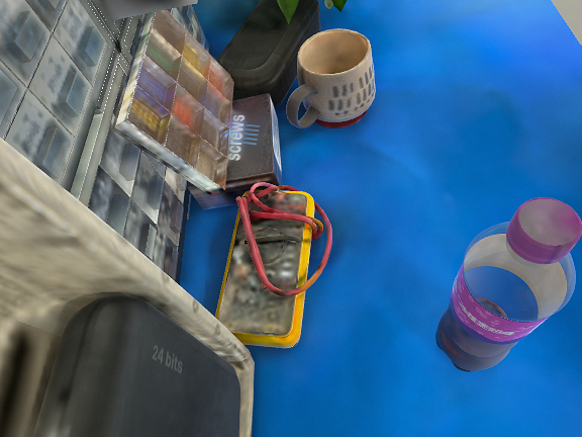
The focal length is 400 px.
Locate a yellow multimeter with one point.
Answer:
[290, 217]

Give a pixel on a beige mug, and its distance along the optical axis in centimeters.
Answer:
[329,59], 57.0 centimeters

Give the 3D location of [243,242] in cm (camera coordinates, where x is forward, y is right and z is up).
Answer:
(43.7, -5.2, -2.6)

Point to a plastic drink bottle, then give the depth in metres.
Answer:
(485, 295), 0.227 metres

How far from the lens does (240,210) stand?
1.403 feet

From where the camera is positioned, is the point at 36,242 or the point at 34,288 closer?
the point at 36,242

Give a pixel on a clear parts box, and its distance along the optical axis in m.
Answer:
[178, 92], 0.444 m

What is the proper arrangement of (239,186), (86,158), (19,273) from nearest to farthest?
(19,273)
(86,158)
(239,186)

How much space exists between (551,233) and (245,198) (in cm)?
30.8

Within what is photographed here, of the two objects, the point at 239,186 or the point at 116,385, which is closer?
the point at 116,385

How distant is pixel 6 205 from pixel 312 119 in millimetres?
424

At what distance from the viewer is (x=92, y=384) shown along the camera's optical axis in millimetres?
197

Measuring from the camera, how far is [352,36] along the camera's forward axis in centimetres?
52.6

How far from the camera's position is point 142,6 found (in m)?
0.395

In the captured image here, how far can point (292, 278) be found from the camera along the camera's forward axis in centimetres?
40.9

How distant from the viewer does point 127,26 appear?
1.432ft

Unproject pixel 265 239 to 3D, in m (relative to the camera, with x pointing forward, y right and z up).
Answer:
(0.423, -0.027, -0.022)

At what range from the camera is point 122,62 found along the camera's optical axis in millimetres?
417

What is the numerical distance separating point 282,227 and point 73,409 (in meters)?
0.278

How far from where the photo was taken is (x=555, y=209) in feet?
0.628

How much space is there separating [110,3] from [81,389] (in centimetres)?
35.9
